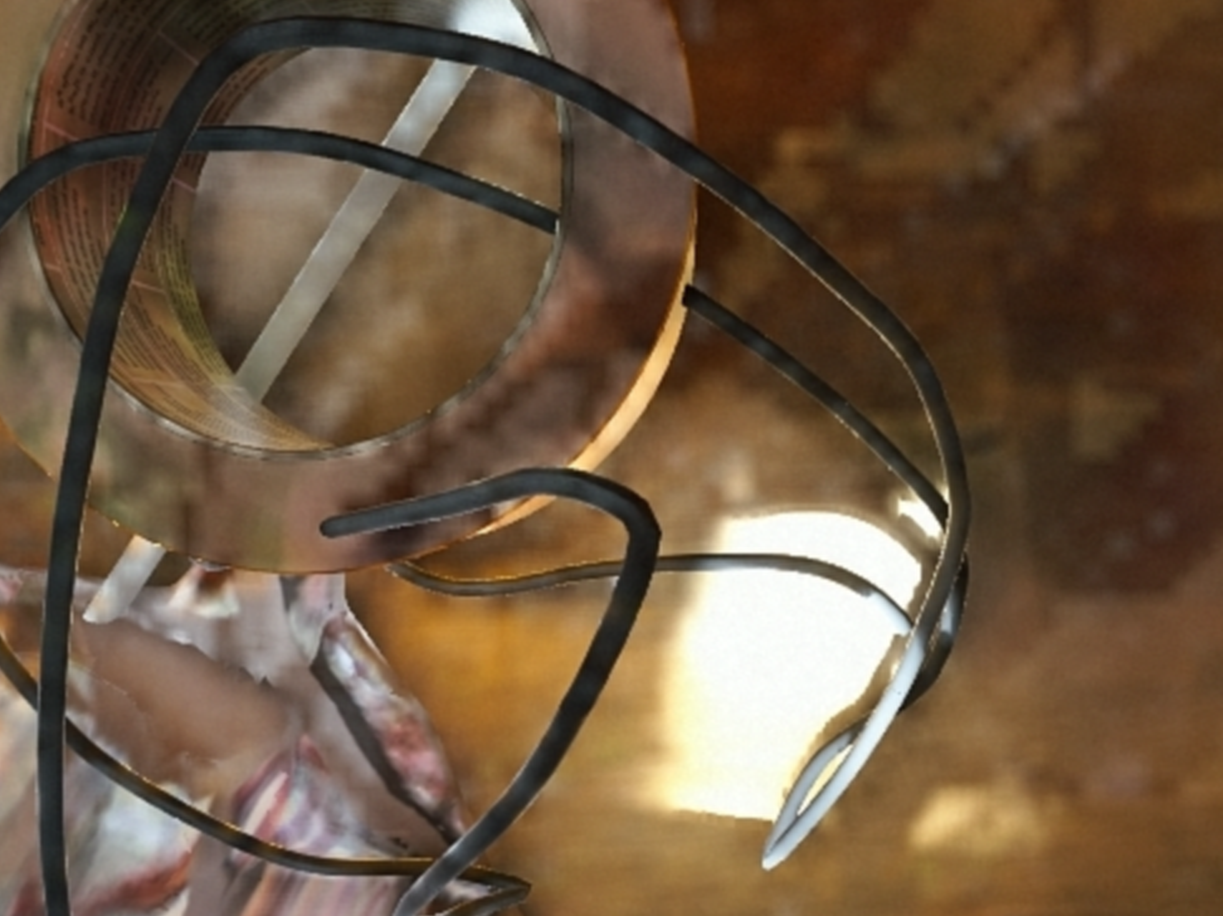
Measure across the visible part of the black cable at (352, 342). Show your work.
Physical size: about 9.2 cm
Edges: (231, 33), (532, 802)
Apparent size = sqrt((532 - 231)^2 + (802 - 33)^2) = 826 px
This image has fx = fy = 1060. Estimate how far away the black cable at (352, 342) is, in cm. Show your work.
Distance = focal length * physical size / apparent size = 1060 * 9.2 / 826 = 11.8 cm
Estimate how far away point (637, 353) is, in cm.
14.1
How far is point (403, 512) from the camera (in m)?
0.133
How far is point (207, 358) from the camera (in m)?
0.193
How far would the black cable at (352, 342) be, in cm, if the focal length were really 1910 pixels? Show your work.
Distance = focal length * physical size / apparent size = 1910 * 9.2 / 826 = 21.3 cm
